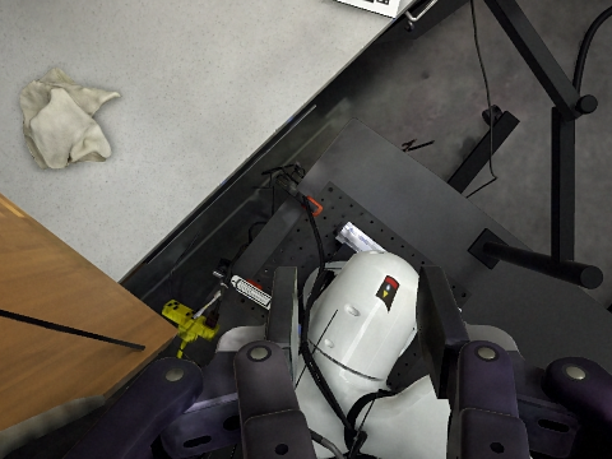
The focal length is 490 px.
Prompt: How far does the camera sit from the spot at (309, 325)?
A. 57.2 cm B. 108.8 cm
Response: A.

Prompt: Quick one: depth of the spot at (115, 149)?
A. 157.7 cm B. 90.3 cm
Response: B.

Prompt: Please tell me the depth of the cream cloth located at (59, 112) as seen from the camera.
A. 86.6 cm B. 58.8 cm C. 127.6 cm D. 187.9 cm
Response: A.

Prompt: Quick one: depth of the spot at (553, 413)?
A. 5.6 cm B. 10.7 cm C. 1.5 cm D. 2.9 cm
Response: B.

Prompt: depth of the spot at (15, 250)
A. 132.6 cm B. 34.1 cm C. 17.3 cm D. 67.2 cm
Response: B.

